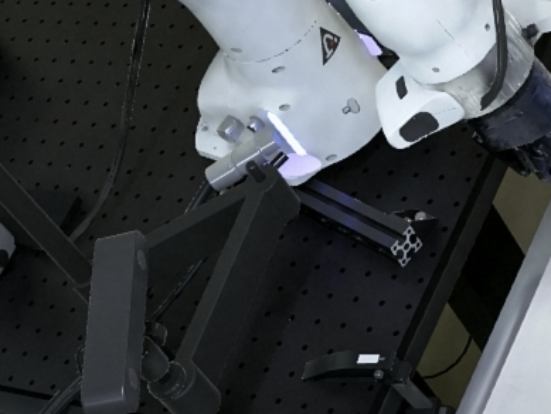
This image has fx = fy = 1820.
Query: Which sits further from the lens, pixel column 194, row 326 or pixel column 408, row 182?
Result: pixel column 408, row 182
Query: How far apart, point to point, are pixel column 65, row 41 and pixel column 194, row 326?
Result: 0.74m
Query: How far into the scene is pixel column 543, row 375, counting from the camera?
Result: 1.62m
Query: Tell me if pixel column 189, row 413 is nearer to the camera than 1m.
Result: no
Query: How distant is pixel column 543, row 375 from pixel column 408, row 182?
Result: 0.27m
Query: Distance of pixel column 228, row 82 relative to pixel column 189, row 413?
Result: 0.39m
Query: Is pixel column 228, row 82 less than 1m out from the lens?
Result: no
Query: Please verify whether the lens is less than 1m from pixel column 65, row 41.
Result: no
